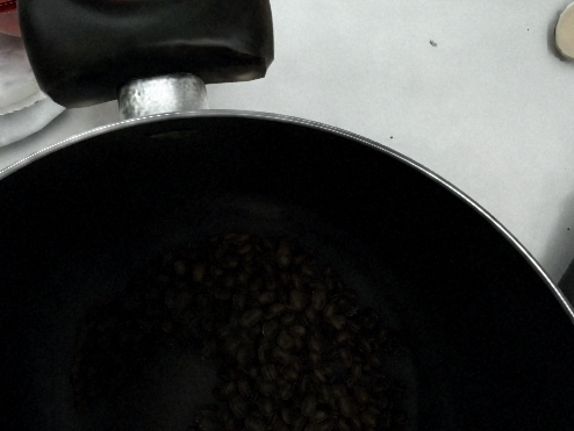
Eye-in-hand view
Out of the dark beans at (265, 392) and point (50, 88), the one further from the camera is the dark beans at (265, 392).
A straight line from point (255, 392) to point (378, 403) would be 0.07m long.
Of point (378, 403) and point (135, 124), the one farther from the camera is point (378, 403).
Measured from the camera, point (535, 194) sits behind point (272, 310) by 0.03m.
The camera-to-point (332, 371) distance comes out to 0.18m.
